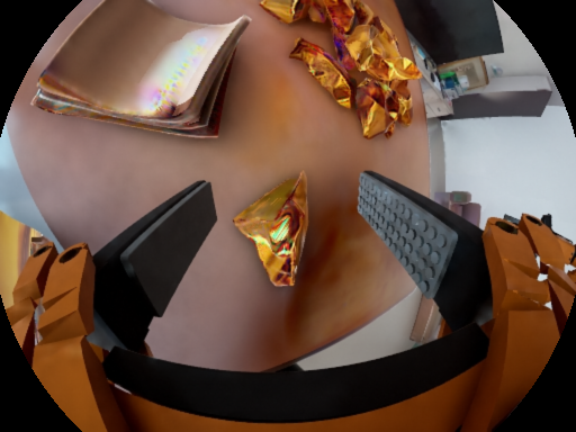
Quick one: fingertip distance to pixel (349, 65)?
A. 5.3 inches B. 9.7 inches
B. 9.7 inches
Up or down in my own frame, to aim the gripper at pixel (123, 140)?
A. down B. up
B. up
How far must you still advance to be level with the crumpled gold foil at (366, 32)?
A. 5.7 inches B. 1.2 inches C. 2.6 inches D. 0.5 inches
A. 5.7 inches
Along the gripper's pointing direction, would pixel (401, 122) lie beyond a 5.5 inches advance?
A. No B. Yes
B. Yes
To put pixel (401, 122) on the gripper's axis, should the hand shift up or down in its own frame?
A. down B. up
B. up
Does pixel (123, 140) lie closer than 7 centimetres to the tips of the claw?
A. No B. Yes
A. No
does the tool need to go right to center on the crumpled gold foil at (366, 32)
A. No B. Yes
B. Yes
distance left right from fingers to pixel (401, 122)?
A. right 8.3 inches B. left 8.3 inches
A. right 8.3 inches
